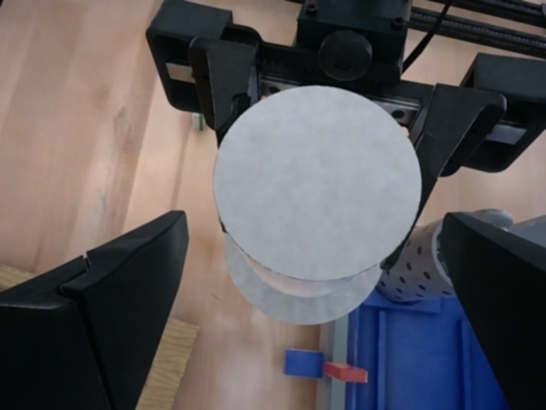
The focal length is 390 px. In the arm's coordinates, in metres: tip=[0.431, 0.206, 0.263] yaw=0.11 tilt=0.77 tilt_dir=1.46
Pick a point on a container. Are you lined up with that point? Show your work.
Container: pixel (328, 162)
Where the gripper would land, going straight down: (235, 292)
Gap right in the image ≈ 0.002 m
Gap up in the image ≈ 0.018 m
Image right, in the arm's axes = (cos(yaw), sin(yaw)) = (cos(0.11), sin(0.11)) = (0.994, 0.110)
Image up, in the arm's axes = (-sin(yaw), cos(yaw)) = (-0.110, 0.994)
Move = gap right × image right + gap up × image up = 0.002 × (0.994, 0.110) + 0.018 × (-0.110, 0.994) = (0.000, 0.018) m
Goal = tip + move = (0.431, 0.206) + (0.000, 0.018) = (0.431, 0.224) m
Distance to move = √(0.000² + 0.018²) = 0.018 m
Lined up (within 0.02 m)? 0.018 < 0.02, so yes
